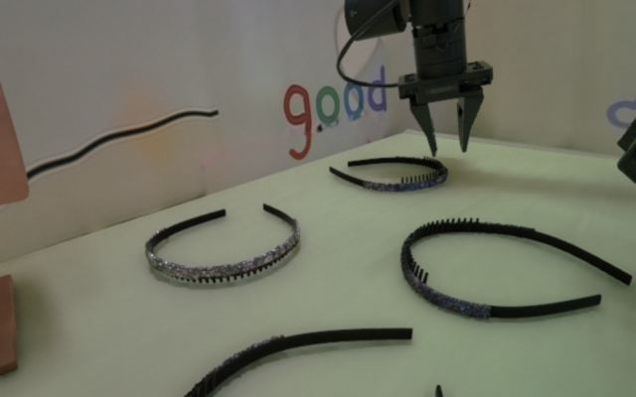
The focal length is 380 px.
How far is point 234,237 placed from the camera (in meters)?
0.364

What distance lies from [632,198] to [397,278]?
31.7 cm

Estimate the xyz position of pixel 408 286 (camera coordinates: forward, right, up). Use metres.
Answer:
(0.278, 0.066, -0.064)

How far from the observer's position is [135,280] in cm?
30.0

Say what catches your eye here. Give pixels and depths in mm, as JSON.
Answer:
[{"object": "beaded headband", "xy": [273, 255], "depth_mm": 301}, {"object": "blue glitter headband", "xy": [415, 161], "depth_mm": 564}]

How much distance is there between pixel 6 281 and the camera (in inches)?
11.44

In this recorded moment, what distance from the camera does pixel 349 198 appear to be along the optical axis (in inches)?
17.63

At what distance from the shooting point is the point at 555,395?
187 millimetres

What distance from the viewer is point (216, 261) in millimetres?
323

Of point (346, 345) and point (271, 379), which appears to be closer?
point (271, 379)

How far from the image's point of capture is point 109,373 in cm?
21.1

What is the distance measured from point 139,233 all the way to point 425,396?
306mm

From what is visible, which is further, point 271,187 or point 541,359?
point 271,187

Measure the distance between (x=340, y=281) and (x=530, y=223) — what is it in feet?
0.678

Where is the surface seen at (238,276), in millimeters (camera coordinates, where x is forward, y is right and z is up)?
(300, -62, -61)

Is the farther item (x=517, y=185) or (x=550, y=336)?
(x=517, y=185)

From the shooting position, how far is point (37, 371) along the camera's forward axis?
0.215 m

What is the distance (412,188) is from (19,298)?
1.272 feet
